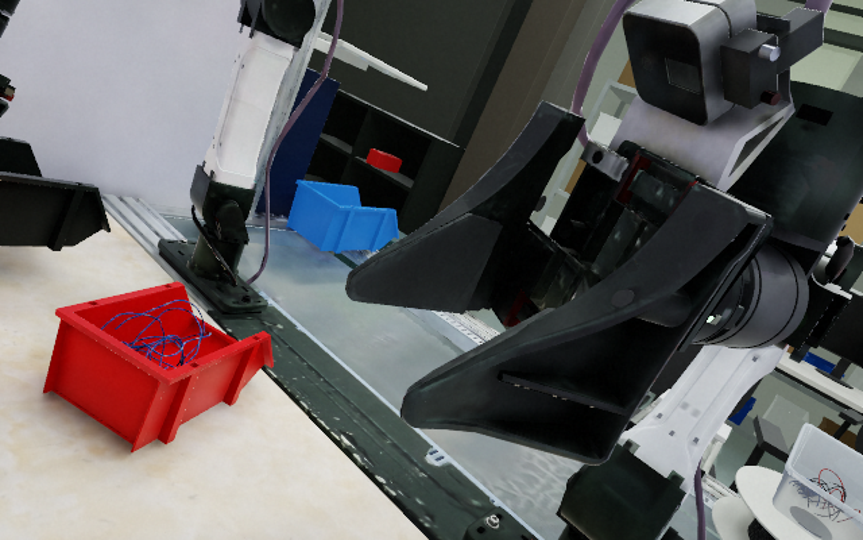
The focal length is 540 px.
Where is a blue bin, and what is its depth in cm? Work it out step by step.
Position in the image: (341, 215)
Edges: (289, 213), (397, 225)
Size in pixels = sqrt((397 - 289)^2 + (225 - 213)^2) = 109 px
Physical size: about 25.5 cm
Distance from the camera = focal length * physical size / size in pixels = 540 * 25.5 / 109 = 126.3 cm
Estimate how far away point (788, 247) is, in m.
0.276
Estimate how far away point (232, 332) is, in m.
0.693
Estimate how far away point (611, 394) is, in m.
0.194
